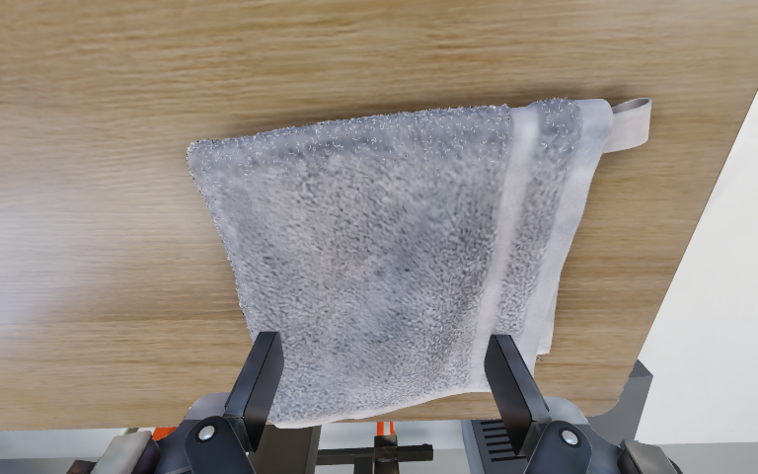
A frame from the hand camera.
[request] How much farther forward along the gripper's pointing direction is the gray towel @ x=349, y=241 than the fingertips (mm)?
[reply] 21 mm.
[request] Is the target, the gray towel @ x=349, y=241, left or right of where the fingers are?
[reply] Left.
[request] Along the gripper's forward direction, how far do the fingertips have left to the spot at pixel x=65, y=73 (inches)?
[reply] 1.7 in.
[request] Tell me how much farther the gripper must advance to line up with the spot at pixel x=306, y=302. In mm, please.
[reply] 20 mm.
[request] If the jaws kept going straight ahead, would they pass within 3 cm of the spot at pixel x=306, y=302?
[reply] No.
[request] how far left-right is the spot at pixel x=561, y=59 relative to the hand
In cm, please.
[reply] 7.5 cm right.
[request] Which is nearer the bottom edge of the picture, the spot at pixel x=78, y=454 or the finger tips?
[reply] The spot at pixel x=78, y=454.
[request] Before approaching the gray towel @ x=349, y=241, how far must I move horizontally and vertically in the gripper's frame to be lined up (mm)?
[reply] 17 mm left; 33 mm up.
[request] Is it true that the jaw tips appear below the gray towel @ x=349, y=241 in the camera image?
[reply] Yes.
